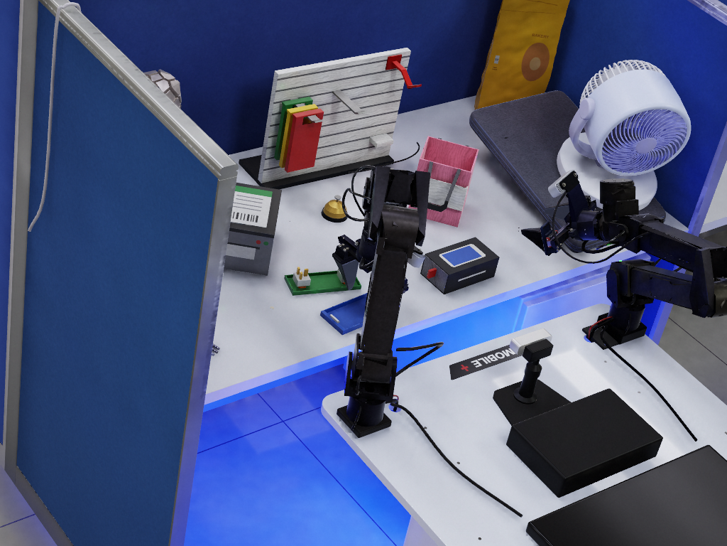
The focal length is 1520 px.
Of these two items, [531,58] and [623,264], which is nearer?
[623,264]

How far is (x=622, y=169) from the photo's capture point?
10.077 ft

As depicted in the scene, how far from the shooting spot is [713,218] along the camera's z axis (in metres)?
3.24

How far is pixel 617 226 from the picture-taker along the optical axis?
9.092 ft

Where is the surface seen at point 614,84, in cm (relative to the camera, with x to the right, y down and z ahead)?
(49.7, -37.3, 300.2)

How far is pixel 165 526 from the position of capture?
8.887 feet

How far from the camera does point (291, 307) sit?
9.031 ft

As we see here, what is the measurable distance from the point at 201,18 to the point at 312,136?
31.0 centimetres

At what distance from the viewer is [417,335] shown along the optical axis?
3.42m

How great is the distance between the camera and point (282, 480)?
11.253 feet

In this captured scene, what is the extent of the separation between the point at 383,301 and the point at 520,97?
1.13 meters

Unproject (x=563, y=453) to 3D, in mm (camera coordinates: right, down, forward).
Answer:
(329, 297, 2494)

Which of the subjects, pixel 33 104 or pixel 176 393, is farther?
pixel 33 104

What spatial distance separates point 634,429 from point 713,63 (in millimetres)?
857

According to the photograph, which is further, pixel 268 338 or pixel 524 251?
pixel 524 251

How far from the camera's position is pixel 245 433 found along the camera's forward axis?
3.53 metres

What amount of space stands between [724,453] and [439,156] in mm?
847
